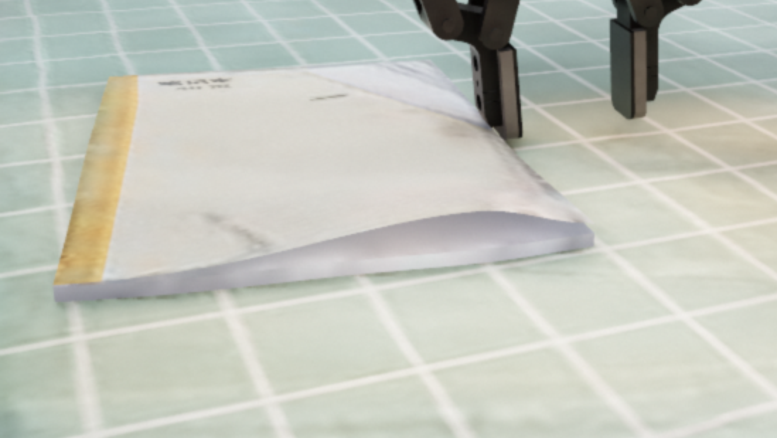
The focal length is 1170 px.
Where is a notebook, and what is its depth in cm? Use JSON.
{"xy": [375, 187], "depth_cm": 38.5}
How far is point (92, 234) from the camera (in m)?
0.353
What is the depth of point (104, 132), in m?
0.440
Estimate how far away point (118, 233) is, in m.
0.354
